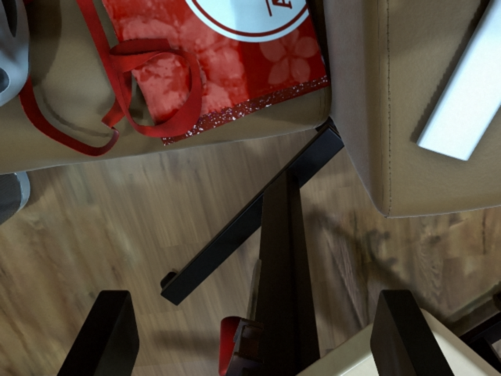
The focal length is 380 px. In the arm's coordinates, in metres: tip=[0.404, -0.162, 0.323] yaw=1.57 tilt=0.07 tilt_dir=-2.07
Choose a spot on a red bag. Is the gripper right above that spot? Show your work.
Red bag: at (189, 46)
Going straight down, the gripper lands at: (270, 82)
Offset right in the image: about -0.087 m
Offset up in the image: about 0.038 m
Image right, in the arm's axes = (cos(yaw), sin(yaw)) = (cos(1.57), sin(1.57)) = (0.001, 1.000)
Image up, in the arm's axes = (-sin(yaw), cos(yaw)) = (-1.000, 0.001)
Move = offset right * image right + offset up * image up = -0.087 * (0.001, 1.000) + 0.038 * (-1.000, 0.001) = (-0.038, -0.087) m
New position = tip + move = (0.404, -0.162) + (-0.038, -0.087) = (0.366, -0.249) m
Length of the move = sqrt((-0.038)^2 + (-0.087)^2) = 0.095 m
Lined up (within 0.02 m)? 0.095 >= 0.02, so no
